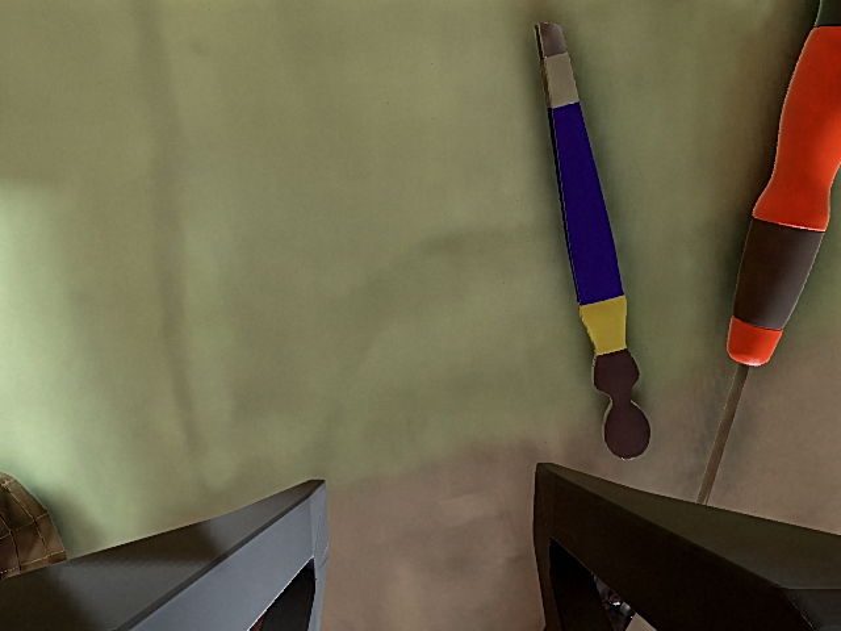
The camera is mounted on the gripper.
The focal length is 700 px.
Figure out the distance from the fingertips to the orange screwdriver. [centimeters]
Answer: 9.7 cm
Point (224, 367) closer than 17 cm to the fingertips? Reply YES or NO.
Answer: YES
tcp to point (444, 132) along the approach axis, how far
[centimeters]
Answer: 5.2 cm
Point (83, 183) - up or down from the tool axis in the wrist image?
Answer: Up
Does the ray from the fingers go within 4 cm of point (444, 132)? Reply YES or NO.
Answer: NO
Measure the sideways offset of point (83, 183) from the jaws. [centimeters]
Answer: 7.7 cm left
